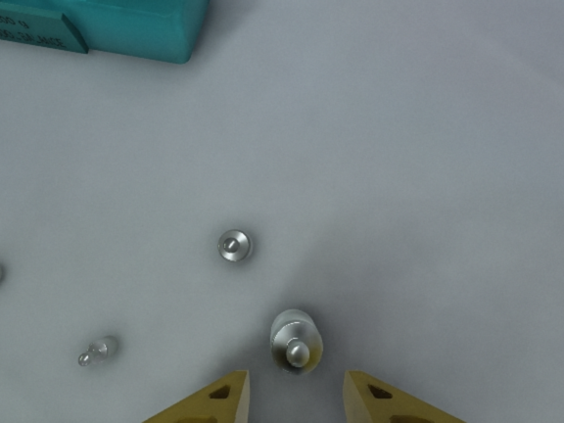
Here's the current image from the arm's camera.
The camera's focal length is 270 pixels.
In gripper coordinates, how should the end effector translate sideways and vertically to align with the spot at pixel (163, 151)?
6.2 cm left, then 6.5 cm up
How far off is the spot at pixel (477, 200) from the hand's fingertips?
Approx. 11.3 cm
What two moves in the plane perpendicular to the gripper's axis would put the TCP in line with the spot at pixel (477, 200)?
8.7 cm right, then 4.5 cm up
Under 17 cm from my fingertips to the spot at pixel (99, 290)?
Yes
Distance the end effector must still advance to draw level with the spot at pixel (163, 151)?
Approx. 6.8 cm
